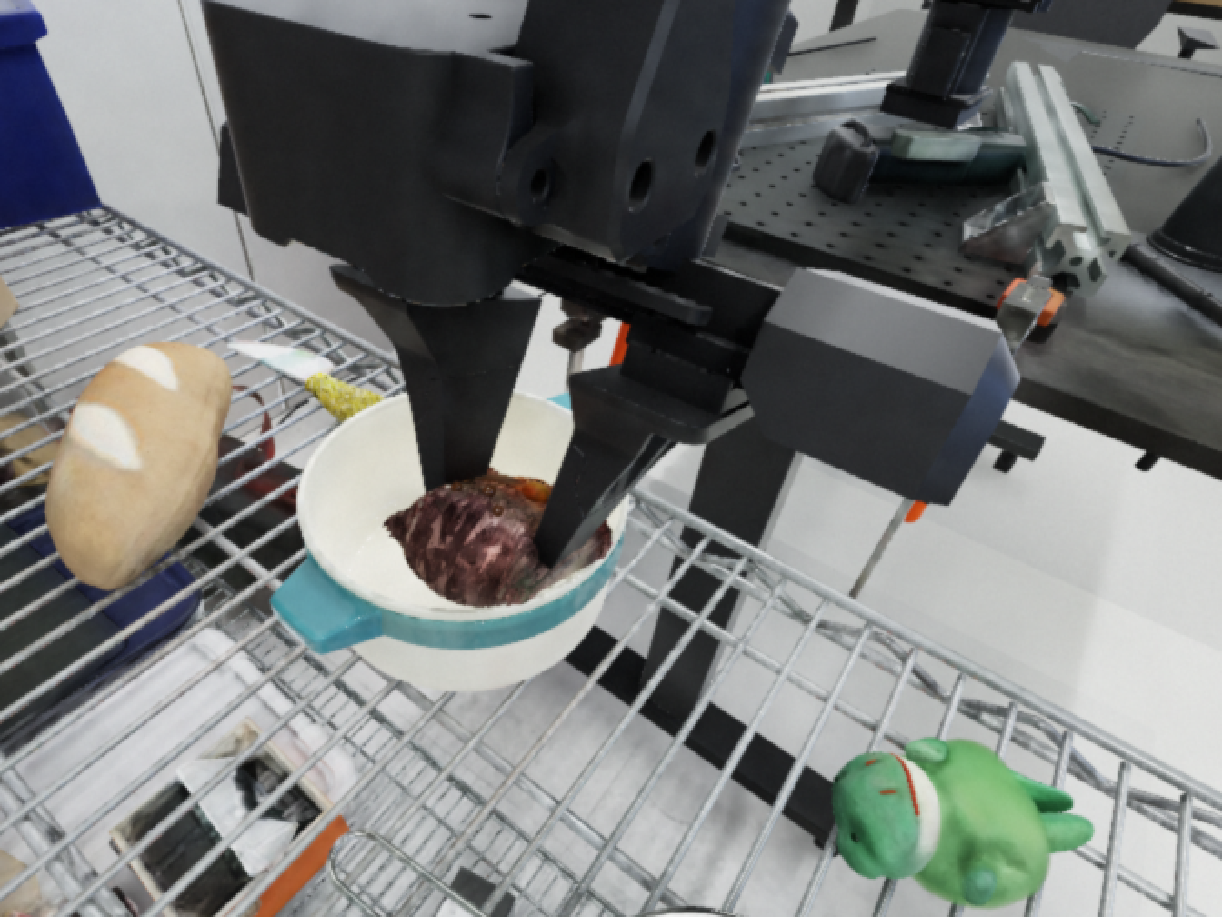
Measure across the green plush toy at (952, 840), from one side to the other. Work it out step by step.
Real size ~ 5.1 cm
Edges: (935, 896), (982, 744)
Size in pixels = sqrt((982 - 935)**2 + (896 - 744)**2) = 159 px
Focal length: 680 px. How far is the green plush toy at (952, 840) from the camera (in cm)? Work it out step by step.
Distance = focal length * real size / size in pixels = 680 * 5.1 / 159 = 21.8 cm
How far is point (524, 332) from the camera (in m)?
0.20
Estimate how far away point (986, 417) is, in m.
0.10
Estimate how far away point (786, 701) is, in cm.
108.2
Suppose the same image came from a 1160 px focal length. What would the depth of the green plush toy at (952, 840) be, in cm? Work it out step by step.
Distance = focal length * real size / size in pixels = 1160 * 5.1 / 159 = 37.2 cm
